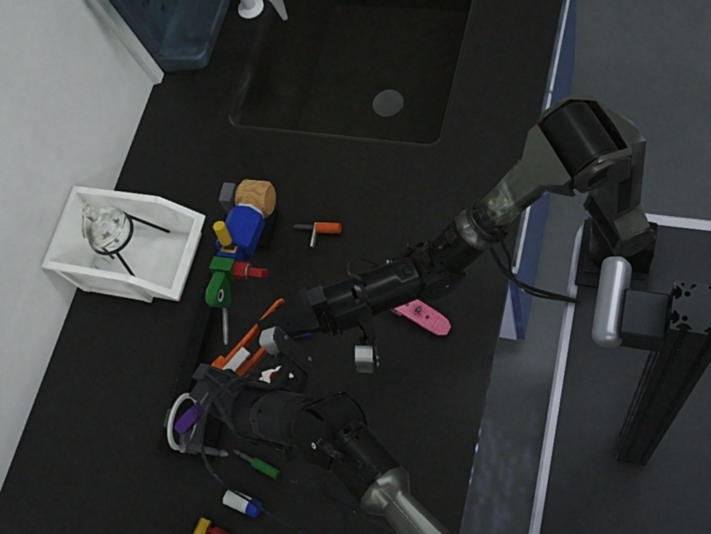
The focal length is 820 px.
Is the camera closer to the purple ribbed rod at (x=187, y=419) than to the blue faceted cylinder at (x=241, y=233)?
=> yep
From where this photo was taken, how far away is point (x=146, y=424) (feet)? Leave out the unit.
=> 4.4
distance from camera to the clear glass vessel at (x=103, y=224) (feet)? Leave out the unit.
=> 4.3
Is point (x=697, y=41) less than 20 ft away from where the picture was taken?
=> yep
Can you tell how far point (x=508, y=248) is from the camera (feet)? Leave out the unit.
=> 4.3
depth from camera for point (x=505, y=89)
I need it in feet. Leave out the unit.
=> 4.7
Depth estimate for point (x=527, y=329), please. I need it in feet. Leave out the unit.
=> 6.6
